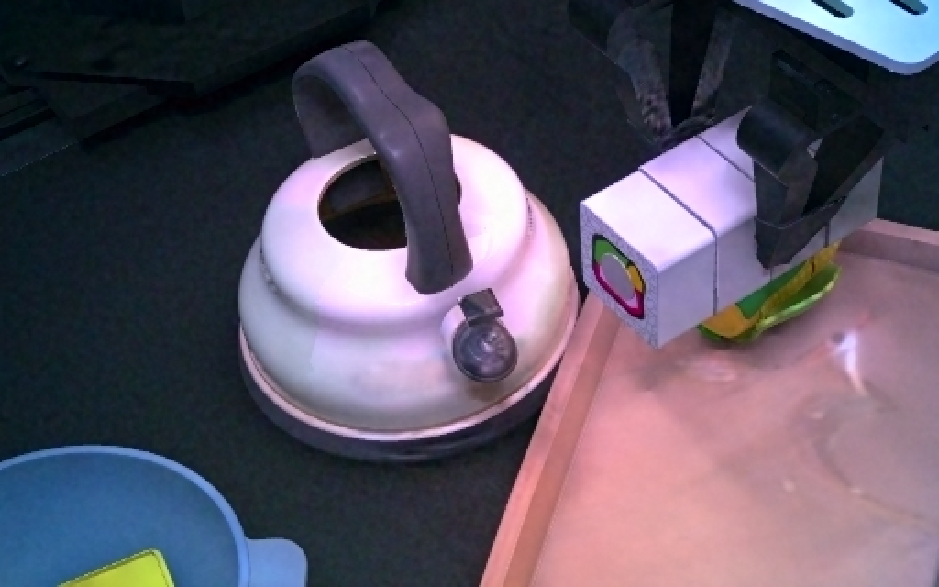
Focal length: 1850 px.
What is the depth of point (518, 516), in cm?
60.5
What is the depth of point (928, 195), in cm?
71.4
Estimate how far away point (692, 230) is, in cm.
54.4
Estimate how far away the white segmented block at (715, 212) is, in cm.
57.1
